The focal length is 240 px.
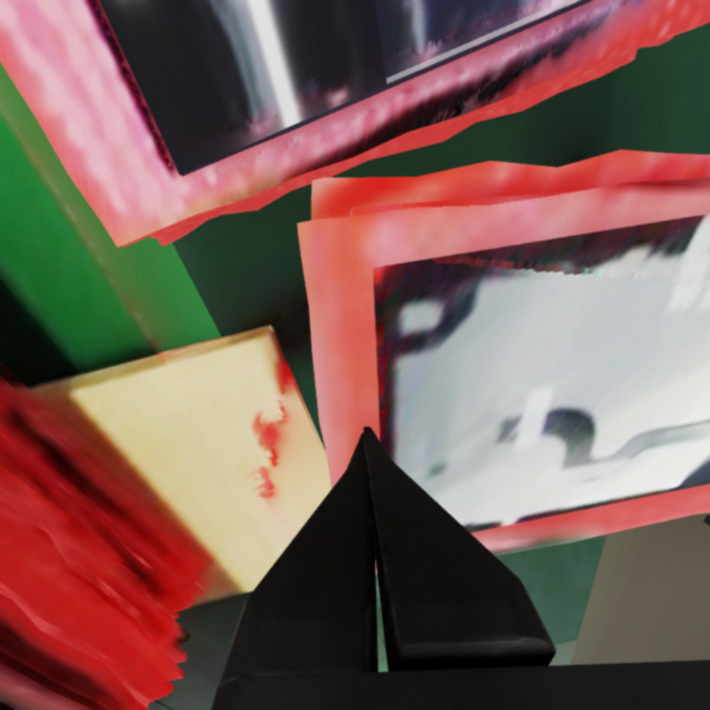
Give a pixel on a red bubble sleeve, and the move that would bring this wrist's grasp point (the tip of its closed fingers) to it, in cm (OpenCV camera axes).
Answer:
(132,198), offset (-9.5, -10.3, -1.4)

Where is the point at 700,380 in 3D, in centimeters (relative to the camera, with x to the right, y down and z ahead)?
(16.2, 1.2, 11.1)

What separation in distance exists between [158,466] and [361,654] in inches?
11.84

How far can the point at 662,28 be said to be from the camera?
0.300ft

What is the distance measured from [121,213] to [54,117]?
31 mm

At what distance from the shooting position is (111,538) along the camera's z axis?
0.717 ft

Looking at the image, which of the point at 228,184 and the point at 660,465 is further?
the point at 660,465

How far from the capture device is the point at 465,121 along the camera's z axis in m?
0.138

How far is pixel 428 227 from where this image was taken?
78mm

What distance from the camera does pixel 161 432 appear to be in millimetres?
227

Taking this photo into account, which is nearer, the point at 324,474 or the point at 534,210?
the point at 534,210

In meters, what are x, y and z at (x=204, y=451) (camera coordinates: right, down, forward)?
(-0.151, 0.097, 0.240)

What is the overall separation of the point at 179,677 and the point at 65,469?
23.1 centimetres

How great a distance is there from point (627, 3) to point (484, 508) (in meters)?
0.223

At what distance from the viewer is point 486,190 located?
8.3 cm

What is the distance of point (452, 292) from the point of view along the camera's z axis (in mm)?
85

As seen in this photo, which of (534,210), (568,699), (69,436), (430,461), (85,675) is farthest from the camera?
(69,436)

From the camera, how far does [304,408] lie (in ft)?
0.764
